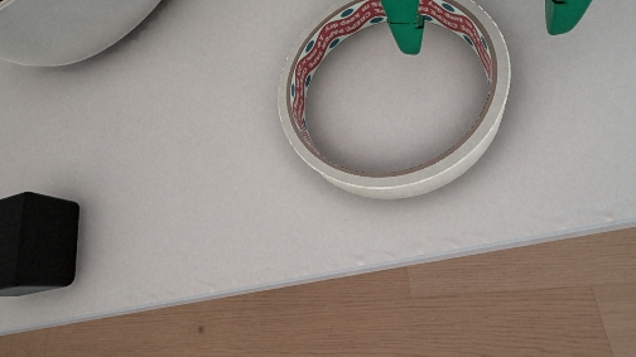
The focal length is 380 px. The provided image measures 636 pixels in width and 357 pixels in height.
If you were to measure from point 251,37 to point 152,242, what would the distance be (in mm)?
119

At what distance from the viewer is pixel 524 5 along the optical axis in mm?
159

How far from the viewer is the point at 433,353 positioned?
800mm

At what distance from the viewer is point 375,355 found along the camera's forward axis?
2.738 feet

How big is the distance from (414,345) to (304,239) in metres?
0.75

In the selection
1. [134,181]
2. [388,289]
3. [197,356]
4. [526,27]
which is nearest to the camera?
[526,27]

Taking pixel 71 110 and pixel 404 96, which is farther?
pixel 71 110

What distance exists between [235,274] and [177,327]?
0.95m

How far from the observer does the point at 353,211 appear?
0.16 metres

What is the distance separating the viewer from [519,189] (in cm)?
14.3

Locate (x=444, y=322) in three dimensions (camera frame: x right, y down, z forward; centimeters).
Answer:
(25.7, 28.9, 80.7)

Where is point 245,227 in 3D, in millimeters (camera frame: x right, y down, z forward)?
(-33, 22, 176)

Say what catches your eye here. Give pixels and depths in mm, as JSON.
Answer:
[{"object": "black block", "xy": [18, 259], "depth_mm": 176}, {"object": "masking tape roll", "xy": [465, 154], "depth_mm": 132}]

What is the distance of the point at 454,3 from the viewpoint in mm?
147

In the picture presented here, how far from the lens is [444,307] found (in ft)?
2.67

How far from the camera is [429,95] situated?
0.16m

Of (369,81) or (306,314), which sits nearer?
(369,81)

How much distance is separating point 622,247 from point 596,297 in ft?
0.35
